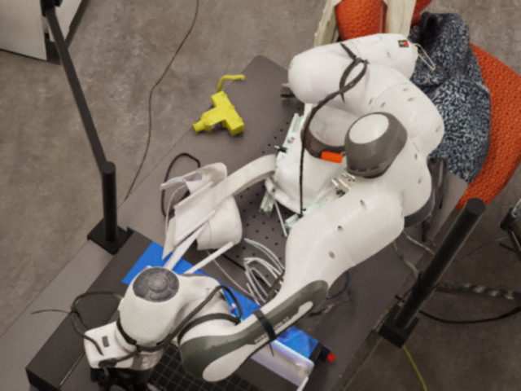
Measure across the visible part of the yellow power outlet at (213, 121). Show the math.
Actual span ≈ 10.4 cm
Endpoints: (196, 132), (234, 109)
Span in the image = √((234 − 196)² + (132 − 109)²) = 44 px
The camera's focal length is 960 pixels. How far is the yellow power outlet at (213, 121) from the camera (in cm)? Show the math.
Distance = focal length × actual span / span in the image = 960 × 10.4 / 44 = 226.9 cm
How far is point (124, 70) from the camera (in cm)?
317.7
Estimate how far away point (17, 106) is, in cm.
306.0
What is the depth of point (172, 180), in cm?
203.0
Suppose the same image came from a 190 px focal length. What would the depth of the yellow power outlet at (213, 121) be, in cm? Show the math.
Distance = focal length × actual span / span in the image = 190 × 10.4 / 44 = 44.9 cm
